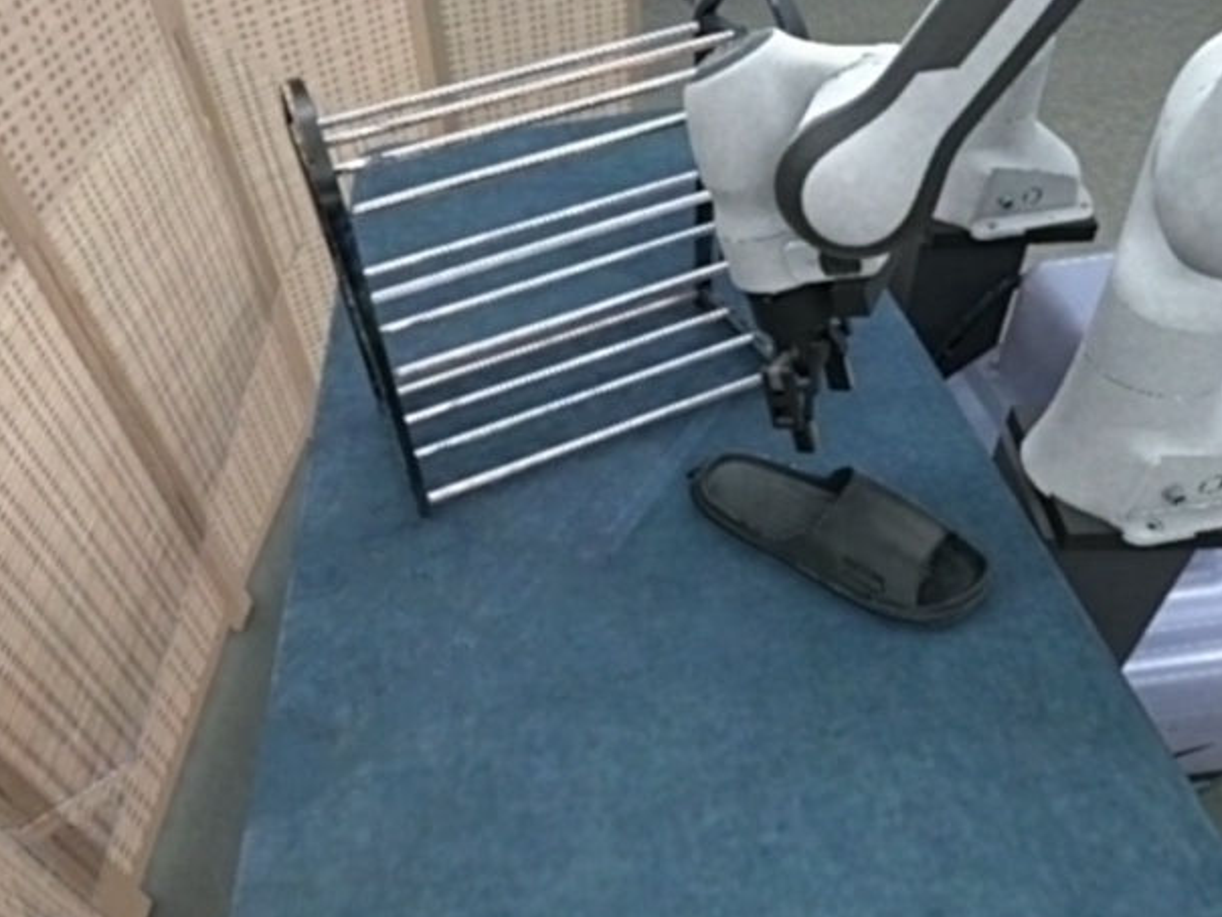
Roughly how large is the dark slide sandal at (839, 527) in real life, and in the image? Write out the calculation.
True size ~ 27.2 cm
Edge pixels: (712, 456), (975, 604)
Size in pixels = sqrt((975 - 712)**2 + (604 - 456)**2) = 302 px
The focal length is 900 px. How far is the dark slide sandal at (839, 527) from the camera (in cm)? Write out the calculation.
Distance from the camera = focal length * true size / size in pixels = 900 * 27.2 / 302 = 81.1 cm
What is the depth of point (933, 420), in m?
0.956
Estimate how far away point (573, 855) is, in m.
0.666
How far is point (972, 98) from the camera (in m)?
0.507
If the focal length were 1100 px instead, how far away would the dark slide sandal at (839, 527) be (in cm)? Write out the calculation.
Distance from the camera = focal length * true size / size in pixels = 1100 * 27.2 / 302 = 99.1 cm
